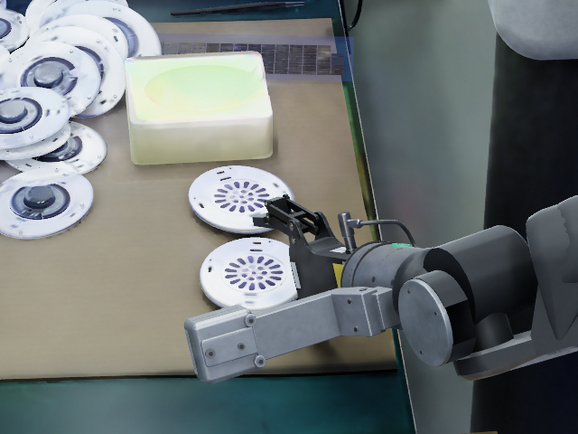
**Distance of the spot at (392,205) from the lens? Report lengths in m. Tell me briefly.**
The depth is 3.04m.

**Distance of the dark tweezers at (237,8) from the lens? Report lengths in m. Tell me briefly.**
The depth is 2.04m.

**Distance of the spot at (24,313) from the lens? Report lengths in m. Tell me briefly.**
The depth is 1.65m.

